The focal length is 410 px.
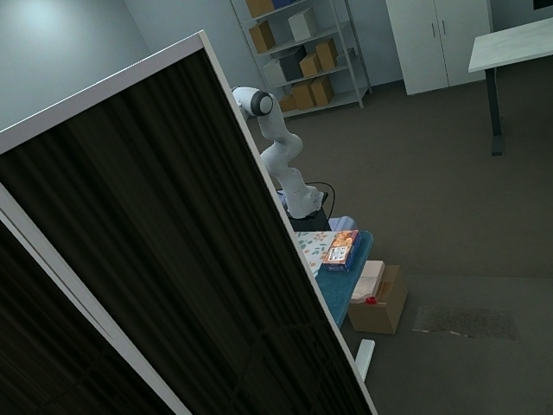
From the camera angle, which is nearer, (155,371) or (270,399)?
(155,371)

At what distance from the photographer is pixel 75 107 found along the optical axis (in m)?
0.735

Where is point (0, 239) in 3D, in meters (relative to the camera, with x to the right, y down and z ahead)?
(-0.777, 0.091, 1.163)

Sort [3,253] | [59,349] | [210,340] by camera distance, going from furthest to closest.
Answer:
[59,349] > [3,253] > [210,340]

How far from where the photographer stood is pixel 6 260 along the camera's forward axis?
119.2cm

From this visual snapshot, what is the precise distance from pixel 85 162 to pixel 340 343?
950 mm

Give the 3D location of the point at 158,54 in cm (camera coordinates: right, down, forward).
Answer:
(-23.2, -30.1, 81.1)

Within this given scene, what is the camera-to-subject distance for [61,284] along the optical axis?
1232 mm

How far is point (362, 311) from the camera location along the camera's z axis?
7.158ft

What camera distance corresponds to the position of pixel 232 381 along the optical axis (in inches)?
42.43

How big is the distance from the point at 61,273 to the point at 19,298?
0.610 m

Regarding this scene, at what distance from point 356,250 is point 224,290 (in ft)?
2.729

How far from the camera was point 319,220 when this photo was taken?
2104 mm

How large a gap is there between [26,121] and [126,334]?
0.461m

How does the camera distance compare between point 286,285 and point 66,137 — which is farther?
point 286,285

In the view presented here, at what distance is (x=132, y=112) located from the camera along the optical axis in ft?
2.636

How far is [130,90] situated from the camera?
0.793 meters

